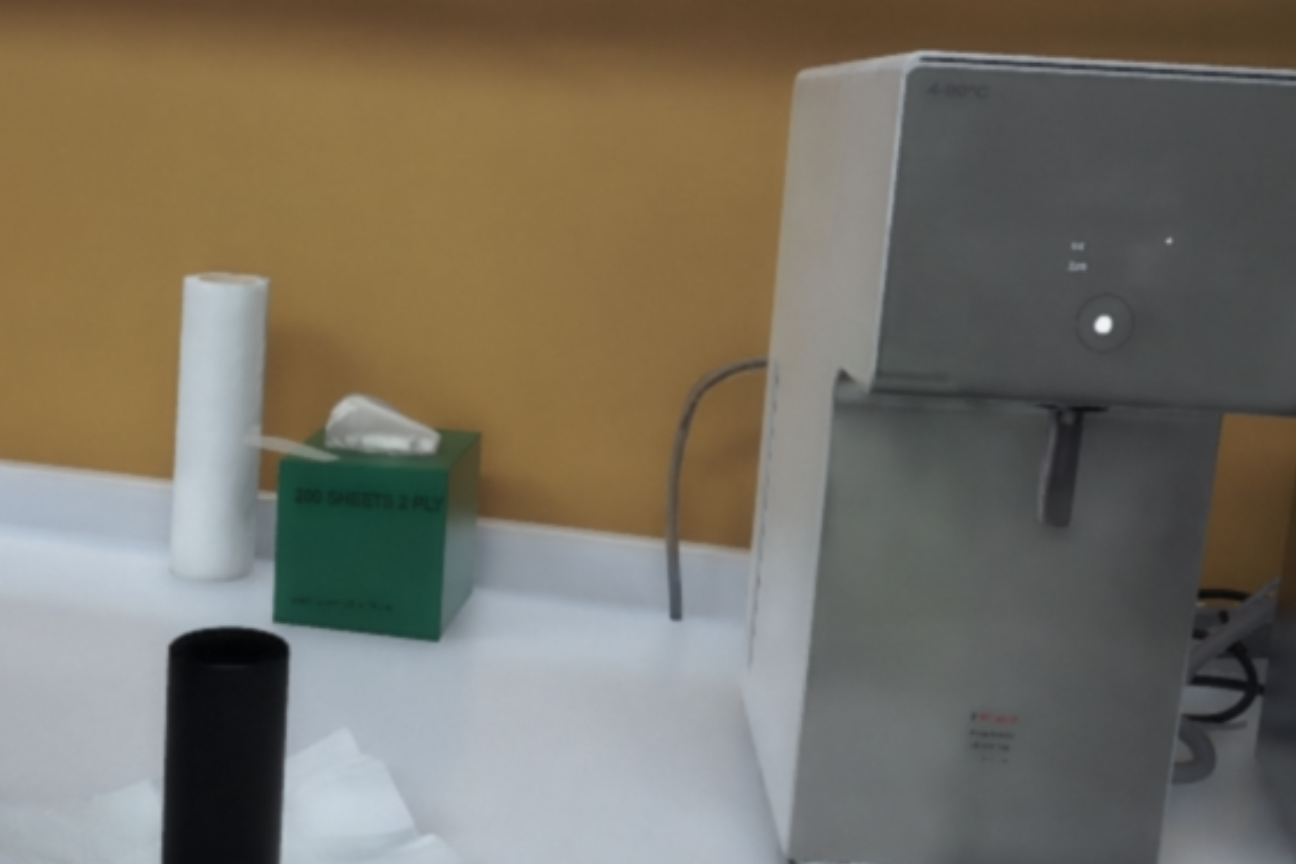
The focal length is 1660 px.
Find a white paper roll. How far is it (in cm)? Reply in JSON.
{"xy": [216, 550], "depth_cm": 117.9}
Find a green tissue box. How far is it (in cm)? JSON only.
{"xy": [393, 488], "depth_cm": 107.9}
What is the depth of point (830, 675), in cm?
76.1
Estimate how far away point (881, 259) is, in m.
0.64
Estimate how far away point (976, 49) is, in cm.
110.9
